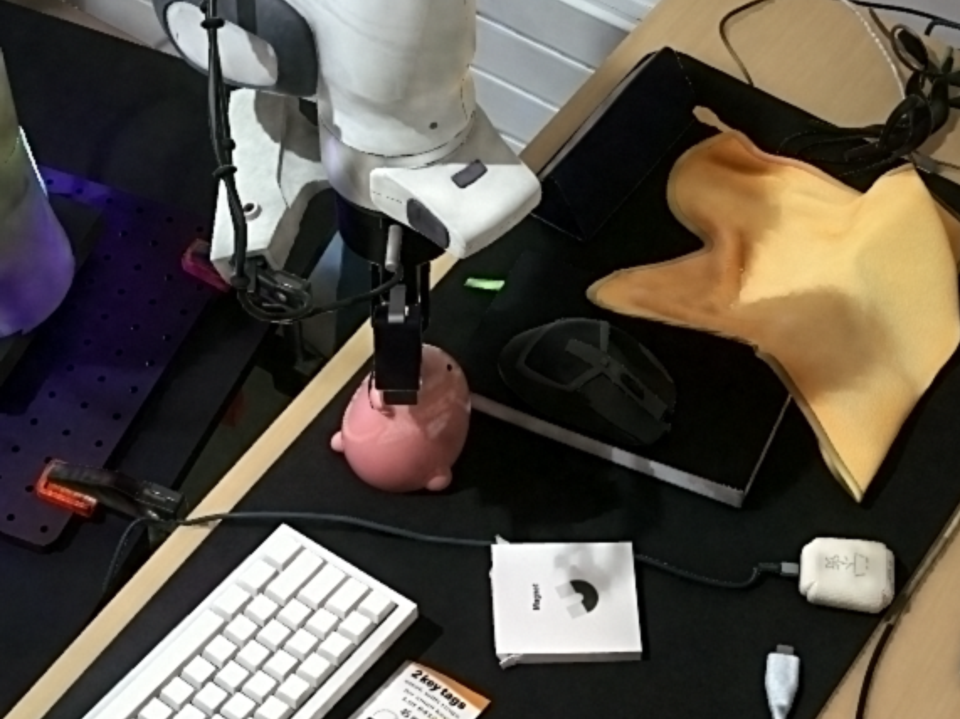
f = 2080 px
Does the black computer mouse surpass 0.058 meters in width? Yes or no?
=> Yes.
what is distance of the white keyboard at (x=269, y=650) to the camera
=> Approximately 1.29 meters.
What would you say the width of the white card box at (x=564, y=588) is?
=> Approximately 0.09 meters.
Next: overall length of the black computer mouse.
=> Approximately 0.12 meters.
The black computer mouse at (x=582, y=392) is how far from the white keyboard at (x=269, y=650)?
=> Approximately 0.27 meters.
